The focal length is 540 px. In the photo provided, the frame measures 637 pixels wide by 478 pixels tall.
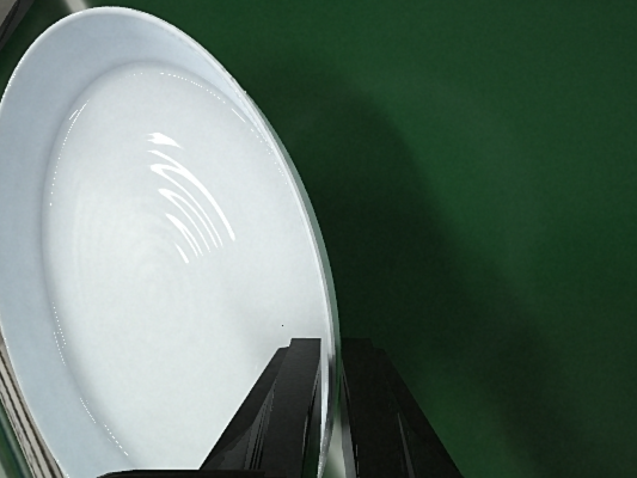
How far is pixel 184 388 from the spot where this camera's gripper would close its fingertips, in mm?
73

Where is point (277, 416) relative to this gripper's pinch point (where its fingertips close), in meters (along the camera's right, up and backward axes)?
(-0.010, 0.001, 0.041)

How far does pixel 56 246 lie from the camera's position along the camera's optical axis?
0.750ft

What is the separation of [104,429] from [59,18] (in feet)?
0.79

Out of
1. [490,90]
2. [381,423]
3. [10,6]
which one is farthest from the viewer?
[10,6]

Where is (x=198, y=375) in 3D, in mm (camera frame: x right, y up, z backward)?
(-40, -46, -181)

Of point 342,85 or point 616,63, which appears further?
point 342,85

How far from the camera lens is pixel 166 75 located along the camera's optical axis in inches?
6.63

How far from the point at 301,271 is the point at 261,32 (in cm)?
13.1

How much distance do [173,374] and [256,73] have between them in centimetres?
13.1

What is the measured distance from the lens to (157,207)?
0.18 meters

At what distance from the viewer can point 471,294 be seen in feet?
0.62

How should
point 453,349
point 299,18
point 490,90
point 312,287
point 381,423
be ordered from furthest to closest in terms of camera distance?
point 299,18
point 453,349
point 490,90
point 312,287
point 381,423

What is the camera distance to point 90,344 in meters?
0.22

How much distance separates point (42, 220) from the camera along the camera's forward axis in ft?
0.75

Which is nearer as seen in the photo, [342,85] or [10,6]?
[342,85]

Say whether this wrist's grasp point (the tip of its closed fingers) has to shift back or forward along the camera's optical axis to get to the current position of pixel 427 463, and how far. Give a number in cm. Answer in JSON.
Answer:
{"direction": "back", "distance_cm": 5.5}

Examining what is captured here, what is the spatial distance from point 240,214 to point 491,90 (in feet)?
0.30

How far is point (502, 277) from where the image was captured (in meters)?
0.18

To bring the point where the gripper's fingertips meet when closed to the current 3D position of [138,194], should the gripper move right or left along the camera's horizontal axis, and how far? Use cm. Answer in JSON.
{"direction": "left", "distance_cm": 6.5}

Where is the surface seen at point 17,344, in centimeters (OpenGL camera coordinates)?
(-12.8, -4.5, -23.2)

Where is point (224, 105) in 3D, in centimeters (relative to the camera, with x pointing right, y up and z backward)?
(-2.7, 3.8, -15.5)

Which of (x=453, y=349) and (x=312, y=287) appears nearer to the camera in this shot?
(x=312, y=287)

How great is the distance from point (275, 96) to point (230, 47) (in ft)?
0.12

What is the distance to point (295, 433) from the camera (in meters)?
0.09

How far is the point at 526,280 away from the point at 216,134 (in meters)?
0.11

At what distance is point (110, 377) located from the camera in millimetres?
218
